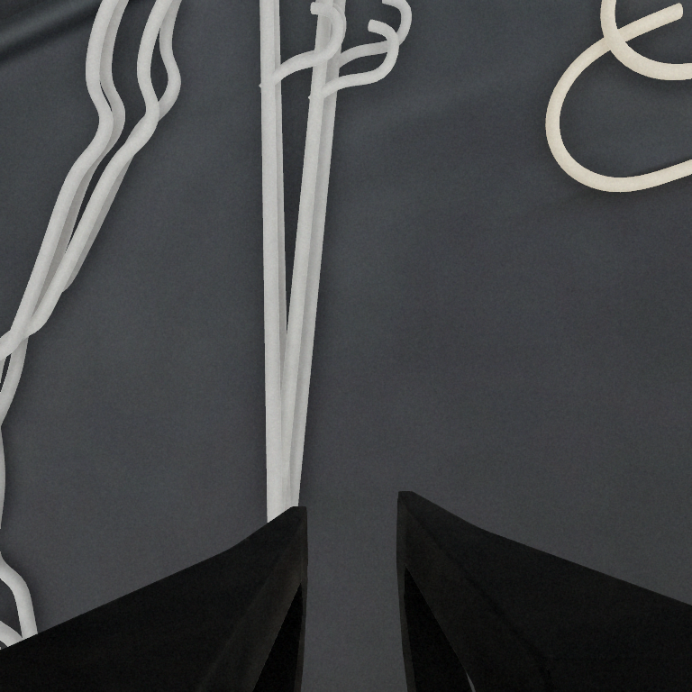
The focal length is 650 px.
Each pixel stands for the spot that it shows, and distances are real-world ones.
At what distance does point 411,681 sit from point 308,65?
0.649ft

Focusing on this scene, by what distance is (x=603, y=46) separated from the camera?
215mm

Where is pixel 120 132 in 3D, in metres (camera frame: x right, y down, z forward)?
(-0.088, -0.084, 0.253)

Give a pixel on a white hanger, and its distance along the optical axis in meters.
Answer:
(286,423), 0.213 meters

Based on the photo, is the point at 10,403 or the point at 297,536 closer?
the point at 297,536

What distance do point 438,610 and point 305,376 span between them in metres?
0.153

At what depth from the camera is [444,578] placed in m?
0.071

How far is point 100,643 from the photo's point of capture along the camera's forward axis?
0.051 metres

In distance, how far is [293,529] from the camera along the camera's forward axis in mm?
95

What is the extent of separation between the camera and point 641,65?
207mm

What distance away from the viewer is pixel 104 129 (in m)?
0.241

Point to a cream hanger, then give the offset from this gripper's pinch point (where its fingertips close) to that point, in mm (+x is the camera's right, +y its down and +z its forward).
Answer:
(561, 86), offset (71, -120, 98)

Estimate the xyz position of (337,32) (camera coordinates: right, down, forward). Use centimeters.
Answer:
(-0.3, -10.8, 22.3)

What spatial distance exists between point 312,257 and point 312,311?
0.019 meters

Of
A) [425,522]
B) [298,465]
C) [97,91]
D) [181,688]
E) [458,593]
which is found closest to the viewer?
[181,688]

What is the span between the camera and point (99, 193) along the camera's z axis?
0.797ft

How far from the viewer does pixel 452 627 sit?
6.7cm

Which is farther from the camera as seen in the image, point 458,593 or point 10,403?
point 10,403

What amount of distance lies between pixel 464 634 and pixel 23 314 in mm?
222
